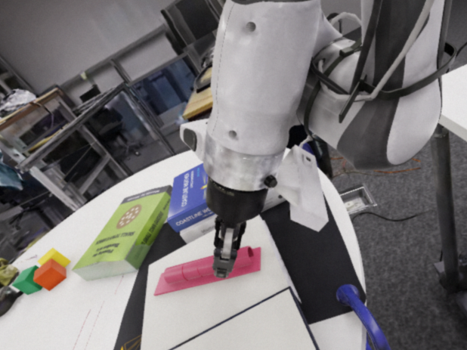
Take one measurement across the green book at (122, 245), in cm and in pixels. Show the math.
Real size: about 28.3 cm
Endpoints: (98, 278), (167, 185)
Size in pixels = sqrt((167 - 98)^2 + (278 - 185)^2) = 116 px
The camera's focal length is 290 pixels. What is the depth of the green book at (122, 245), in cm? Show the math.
Depth = focal length * real size / size in pixels = 290 * 28.3 / 116 = 70.8 cm
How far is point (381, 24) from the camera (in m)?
0.183
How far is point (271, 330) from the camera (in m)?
0.349
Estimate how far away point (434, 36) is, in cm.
19.9
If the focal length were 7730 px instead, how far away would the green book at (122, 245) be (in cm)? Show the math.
Depth = focal length * real size / size in pixels = 7730 * 28.3 / 116 = 1885.9 cm
